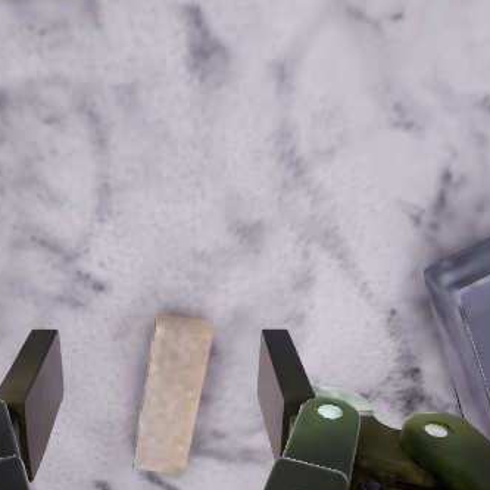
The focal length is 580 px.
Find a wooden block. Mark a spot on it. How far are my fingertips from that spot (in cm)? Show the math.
Where the fingertips would meet: at (161, 355), depth ~ 16.2 cm
Wooden block: at (178, 346), depth ~ 25.2 cm
Forward = object depth - fingertip depth = 25.2 - 16.2 = 9.0 cm
Right of the fingertips ~ 0.5 cm
Down from the fingertips ~ 0.6 cm
Distance = sqrt(forward**2 + right**2 + down**2) = sqrt(9.0**2 + 0.5**2 + 0.6**2) = 9.0 cm
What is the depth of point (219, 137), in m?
0.23
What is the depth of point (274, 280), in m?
0.26
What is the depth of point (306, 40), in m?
0.22
